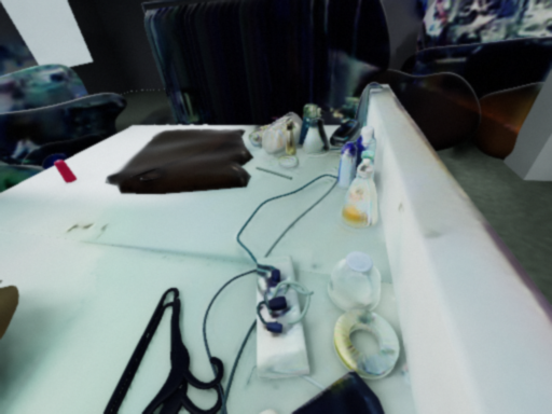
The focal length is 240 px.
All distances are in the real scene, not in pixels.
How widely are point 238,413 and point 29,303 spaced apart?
614mm

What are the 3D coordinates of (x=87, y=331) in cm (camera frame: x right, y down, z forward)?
(-42.4, 28.0, 54.7)

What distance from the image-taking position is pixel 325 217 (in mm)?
798

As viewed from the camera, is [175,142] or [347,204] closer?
[347,204]

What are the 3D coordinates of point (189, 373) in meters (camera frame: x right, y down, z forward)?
(-0.162, 0.310, 0.453)

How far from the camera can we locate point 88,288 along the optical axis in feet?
2.113

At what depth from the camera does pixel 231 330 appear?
52.2cm

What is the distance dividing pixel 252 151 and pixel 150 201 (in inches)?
21.84

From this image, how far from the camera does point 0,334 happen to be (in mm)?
453

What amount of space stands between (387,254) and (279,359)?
1.279ft

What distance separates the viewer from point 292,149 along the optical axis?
1182 millimetres

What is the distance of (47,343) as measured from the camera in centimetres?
53.3

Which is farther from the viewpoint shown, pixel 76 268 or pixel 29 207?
pixel 29 207

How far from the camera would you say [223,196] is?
94.7 centimetres

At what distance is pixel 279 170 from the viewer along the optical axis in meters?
1.078

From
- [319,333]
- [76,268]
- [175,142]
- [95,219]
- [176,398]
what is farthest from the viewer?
[175,142]

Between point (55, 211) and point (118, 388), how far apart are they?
2.752ft

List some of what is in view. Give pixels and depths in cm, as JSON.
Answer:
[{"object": "black hanger", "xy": [173, 387], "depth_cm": 43.7}, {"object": "white power strip", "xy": [273, 343], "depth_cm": 46.4}]
